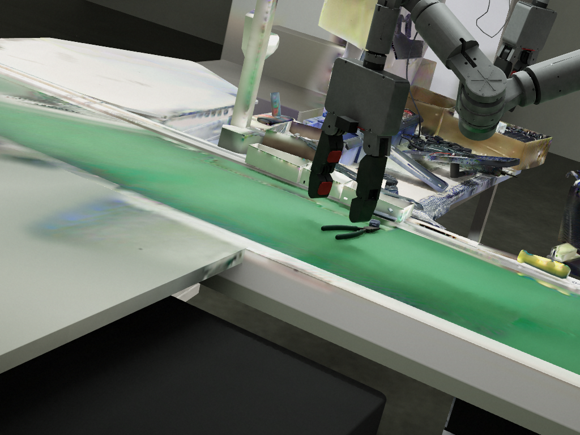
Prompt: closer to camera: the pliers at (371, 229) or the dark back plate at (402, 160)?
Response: the pliers

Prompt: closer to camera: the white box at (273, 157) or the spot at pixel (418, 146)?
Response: the white box at (273, 157)

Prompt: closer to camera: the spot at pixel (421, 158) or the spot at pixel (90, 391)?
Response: the spot at pixel (90, 391)

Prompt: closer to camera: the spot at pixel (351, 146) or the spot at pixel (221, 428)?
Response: the spot at pixel (221, 428)

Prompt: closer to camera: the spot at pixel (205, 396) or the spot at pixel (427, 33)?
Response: the spot at pixel (205, 396)

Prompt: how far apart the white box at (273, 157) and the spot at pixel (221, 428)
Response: 0.94 m

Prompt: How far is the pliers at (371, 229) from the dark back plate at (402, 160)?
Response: 0.50 m

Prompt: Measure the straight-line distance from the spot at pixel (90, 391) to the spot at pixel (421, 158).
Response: 1.43 m

